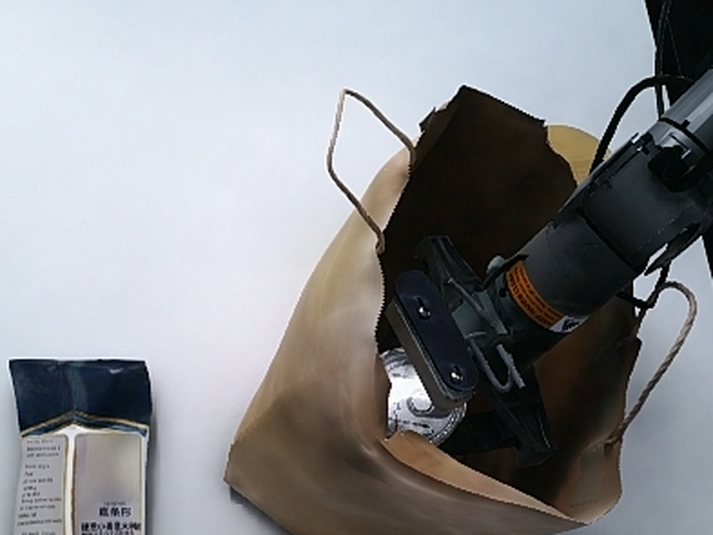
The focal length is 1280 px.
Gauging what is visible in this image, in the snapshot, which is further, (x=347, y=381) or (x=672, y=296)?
(x=672, y=296)

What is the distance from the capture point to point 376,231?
713 mm

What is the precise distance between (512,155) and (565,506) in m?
0.235

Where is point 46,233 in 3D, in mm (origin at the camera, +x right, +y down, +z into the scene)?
(-238, -26, 979)

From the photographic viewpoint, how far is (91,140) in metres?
1.022

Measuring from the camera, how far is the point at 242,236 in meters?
1.016

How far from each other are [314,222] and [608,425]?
359mm

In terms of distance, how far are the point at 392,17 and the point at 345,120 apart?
0.397 feet

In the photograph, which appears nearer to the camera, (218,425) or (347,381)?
(347,381)

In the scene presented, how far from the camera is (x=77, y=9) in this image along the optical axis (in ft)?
3.510

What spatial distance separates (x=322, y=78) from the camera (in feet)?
3.600

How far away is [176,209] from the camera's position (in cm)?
101.3

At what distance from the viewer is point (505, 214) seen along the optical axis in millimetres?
899

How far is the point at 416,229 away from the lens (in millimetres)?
958

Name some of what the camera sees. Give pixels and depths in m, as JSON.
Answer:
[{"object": "food package", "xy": [89, 508], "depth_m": 0.871}]

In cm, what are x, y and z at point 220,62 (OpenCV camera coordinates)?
(-11.5, -17.3, 108.0)

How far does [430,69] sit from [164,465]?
1.405 feet

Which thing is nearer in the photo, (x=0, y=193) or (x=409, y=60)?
(x=0, y=193)
